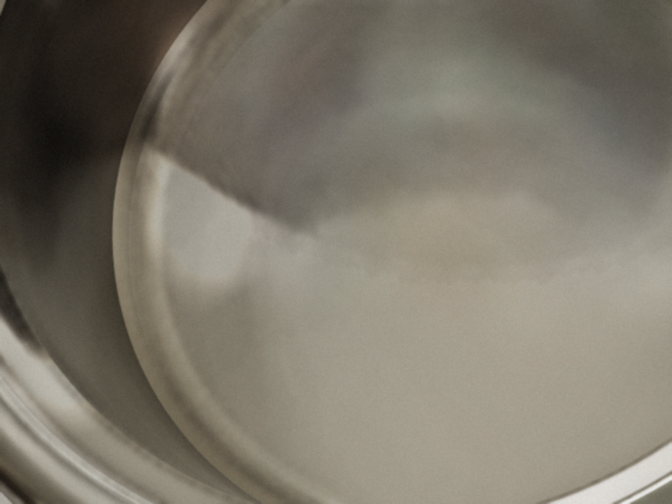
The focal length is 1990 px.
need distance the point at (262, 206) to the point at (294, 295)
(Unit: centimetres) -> 2.5 cm
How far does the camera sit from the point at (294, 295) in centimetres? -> 48.3 cm
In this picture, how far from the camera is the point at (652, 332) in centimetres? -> 46.3 cm
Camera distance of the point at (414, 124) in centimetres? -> 49.1 cm
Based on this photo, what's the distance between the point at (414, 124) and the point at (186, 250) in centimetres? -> 6.4 cm
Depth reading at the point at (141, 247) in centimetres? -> 49.5 cm
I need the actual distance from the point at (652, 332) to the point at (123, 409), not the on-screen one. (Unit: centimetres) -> 12.5 cm
